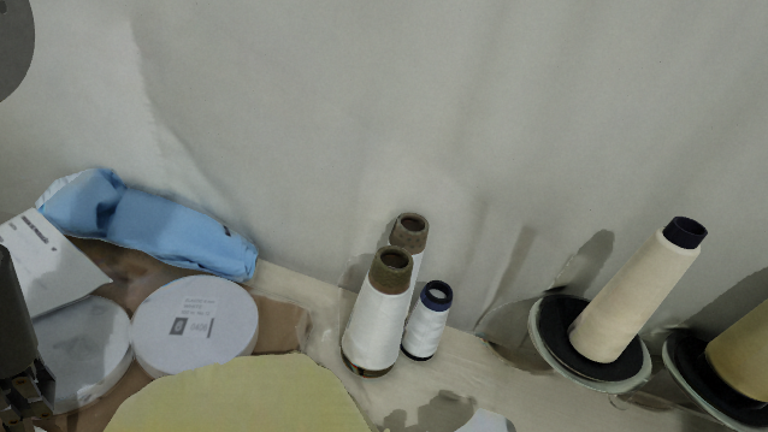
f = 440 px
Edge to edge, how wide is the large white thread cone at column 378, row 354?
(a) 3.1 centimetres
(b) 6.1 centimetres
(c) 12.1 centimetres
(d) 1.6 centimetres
b
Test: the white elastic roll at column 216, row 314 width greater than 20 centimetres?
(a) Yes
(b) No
b
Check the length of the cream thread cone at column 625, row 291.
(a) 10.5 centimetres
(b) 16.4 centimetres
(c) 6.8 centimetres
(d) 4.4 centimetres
b
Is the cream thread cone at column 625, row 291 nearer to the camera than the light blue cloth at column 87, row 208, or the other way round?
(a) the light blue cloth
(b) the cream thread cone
b
